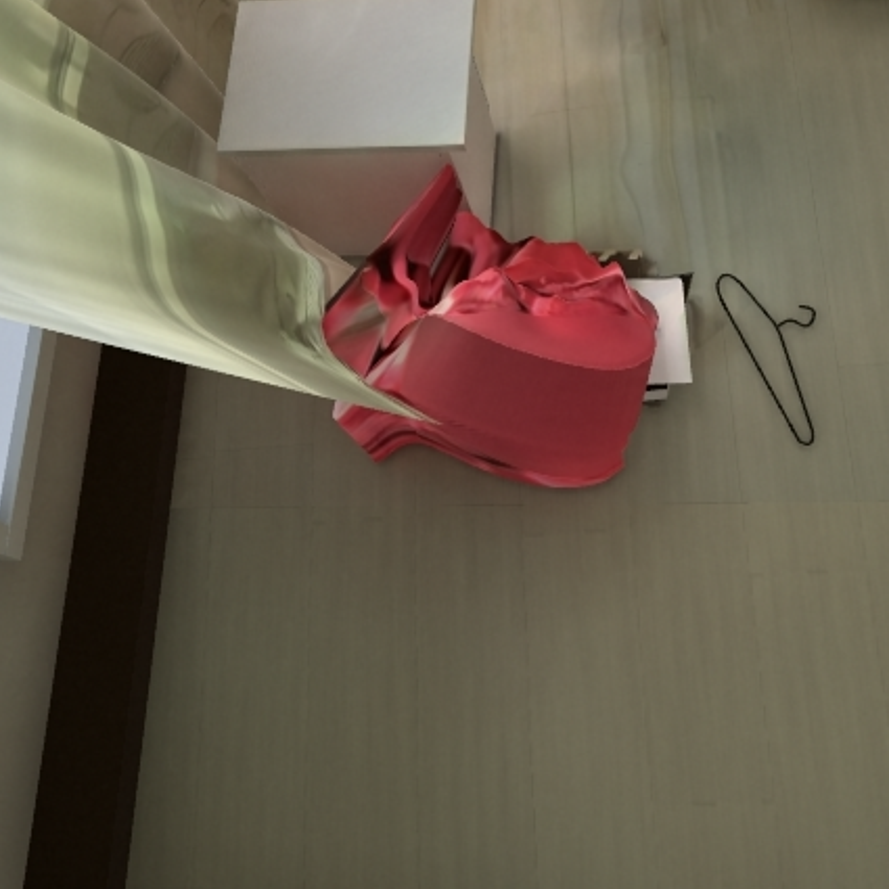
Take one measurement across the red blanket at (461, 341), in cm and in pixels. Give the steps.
Actual size: about 54.1 cm
Opposite edges: (349, 276), (629, 440)
Apparent size = sqrt((629 - 349)^2 + (440 - 276)^2) = 324 px
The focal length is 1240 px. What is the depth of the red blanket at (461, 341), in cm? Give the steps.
Distance = focal length * actual size / apparent size = 1240 * 54.1 / 324 = 207.0 cm
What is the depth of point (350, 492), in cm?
229.7
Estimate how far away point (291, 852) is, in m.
2.085
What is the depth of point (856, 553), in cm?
211.3
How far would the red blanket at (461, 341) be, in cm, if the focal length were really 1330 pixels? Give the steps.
Distance = focal length * actual size / apparent size = 1330 * 54.1 / 324 = 222.1 cm
